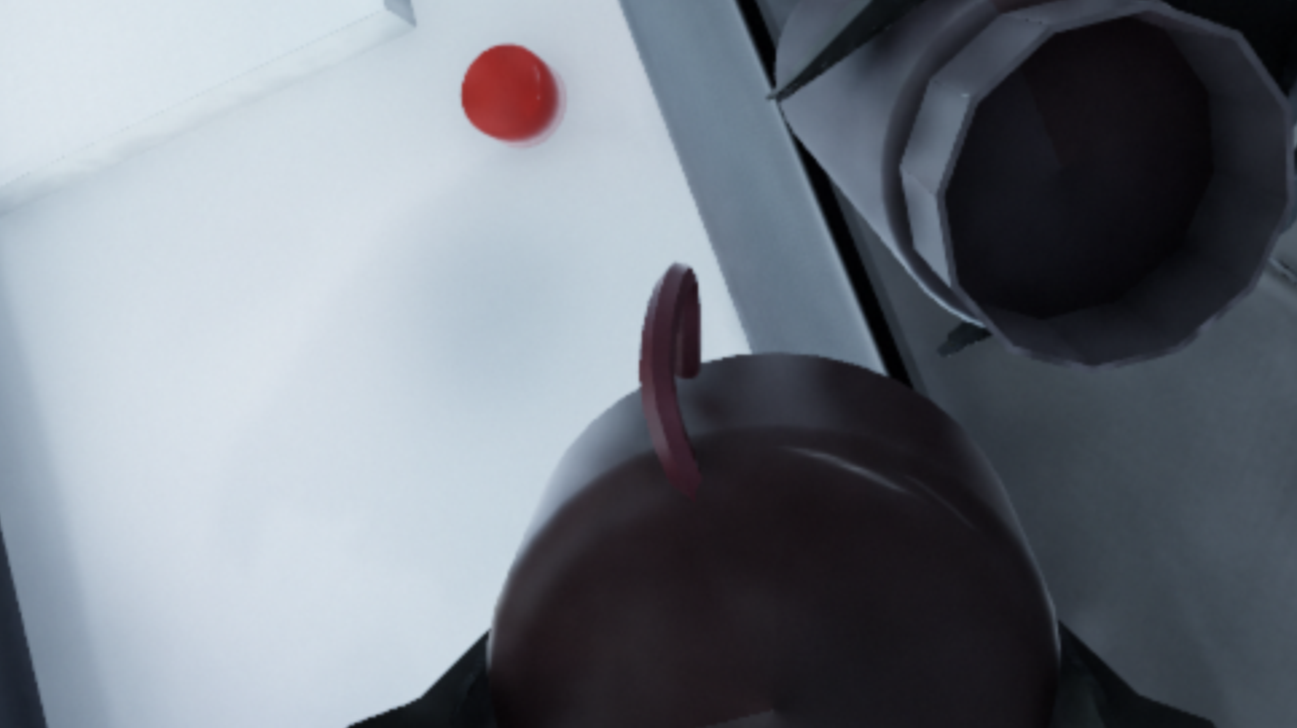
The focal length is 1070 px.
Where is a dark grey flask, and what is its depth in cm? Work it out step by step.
Location: (1086, 181)
Opposite edges: (915, 280), (1222, 27)
Size in the image = sqrt((1222 - 915)^2 + (280 - 27)^2) = 398 px
Real size: about 7.0 cm
Distance from the camera = focal length * real size / size in the image = 1070 * 7.0 / 398 = 18.8 cm
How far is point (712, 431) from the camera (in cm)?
12.1
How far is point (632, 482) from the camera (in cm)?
11.9
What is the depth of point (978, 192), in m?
0.206
